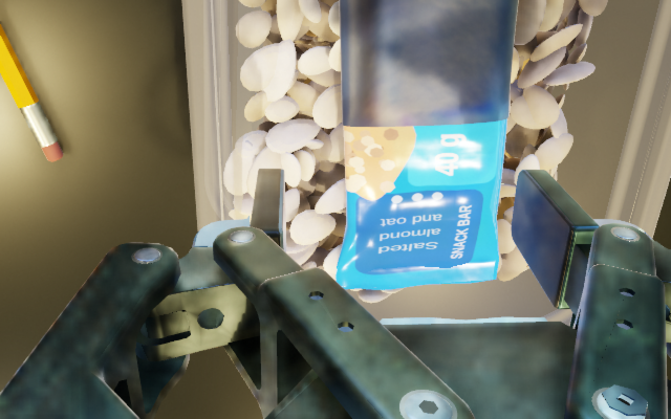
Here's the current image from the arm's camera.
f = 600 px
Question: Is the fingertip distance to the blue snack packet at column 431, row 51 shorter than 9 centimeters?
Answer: Yes

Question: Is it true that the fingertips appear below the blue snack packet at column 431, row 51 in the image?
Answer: Yes

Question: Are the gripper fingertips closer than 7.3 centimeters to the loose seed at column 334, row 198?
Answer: Yes

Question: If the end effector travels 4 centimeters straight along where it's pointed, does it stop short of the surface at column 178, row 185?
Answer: Yes

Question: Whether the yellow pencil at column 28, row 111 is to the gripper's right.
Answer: No

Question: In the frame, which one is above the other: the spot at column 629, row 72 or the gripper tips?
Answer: The spot at column 629, row 72

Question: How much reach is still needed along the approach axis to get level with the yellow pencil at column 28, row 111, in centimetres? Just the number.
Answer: 7.6

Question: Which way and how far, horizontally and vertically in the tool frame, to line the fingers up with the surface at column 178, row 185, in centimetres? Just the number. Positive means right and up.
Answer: (-8.1, -3.4)

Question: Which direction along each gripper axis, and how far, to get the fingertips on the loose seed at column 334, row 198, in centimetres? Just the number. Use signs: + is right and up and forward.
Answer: (-1.7, -1.7, 3.0)

